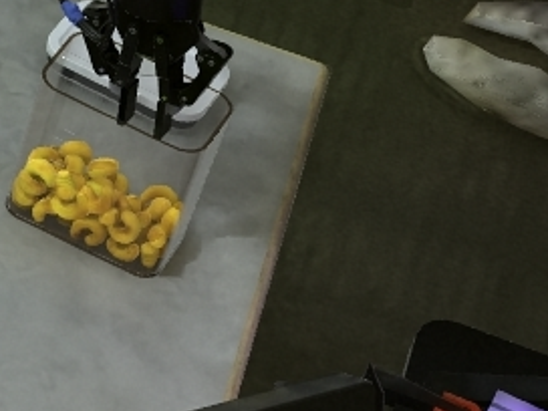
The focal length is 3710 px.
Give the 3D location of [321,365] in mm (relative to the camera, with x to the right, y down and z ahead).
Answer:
(56, 190, 4396)

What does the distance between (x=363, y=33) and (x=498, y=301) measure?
521 millimetres

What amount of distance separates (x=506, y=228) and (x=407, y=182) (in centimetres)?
13.9

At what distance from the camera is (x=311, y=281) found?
4.51 metres

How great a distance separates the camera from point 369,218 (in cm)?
464.0

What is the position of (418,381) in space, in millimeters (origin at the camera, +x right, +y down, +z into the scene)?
(127, 156, 3278)

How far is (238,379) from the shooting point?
3.16 meters

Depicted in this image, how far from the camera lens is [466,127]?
484.7 centimetres

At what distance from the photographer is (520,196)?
476.7 centimetres

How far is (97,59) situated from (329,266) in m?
1.43

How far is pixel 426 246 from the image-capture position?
462.9 cm

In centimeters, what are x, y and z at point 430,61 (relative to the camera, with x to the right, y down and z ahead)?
(20.5, -18.9, 486.8)

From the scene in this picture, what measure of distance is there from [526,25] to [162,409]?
6.437ft

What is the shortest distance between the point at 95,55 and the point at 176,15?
4.07 inches

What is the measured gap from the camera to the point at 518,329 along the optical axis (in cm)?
455.7

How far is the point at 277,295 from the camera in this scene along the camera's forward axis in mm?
4472

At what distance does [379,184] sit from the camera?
4700 millimetres
